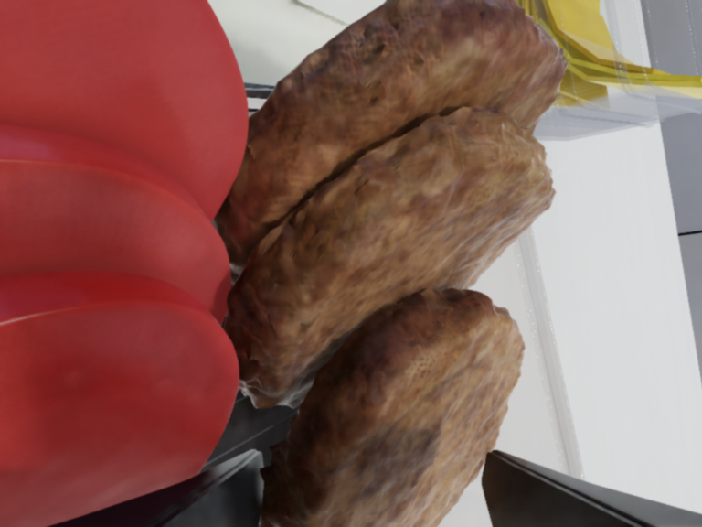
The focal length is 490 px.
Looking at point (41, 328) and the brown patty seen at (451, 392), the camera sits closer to point (41, 328).
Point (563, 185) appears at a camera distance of 30cm.
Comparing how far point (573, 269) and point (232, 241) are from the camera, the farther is point (573, 269).
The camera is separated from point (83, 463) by 7cm.
